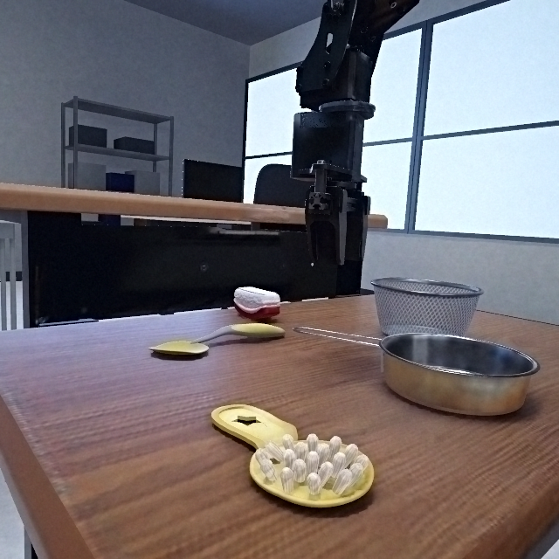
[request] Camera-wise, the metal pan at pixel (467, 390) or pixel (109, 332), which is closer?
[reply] the metal pan at pixel (467, 390)
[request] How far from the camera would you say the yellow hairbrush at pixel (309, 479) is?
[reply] about 176mm
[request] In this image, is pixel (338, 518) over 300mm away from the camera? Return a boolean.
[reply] false
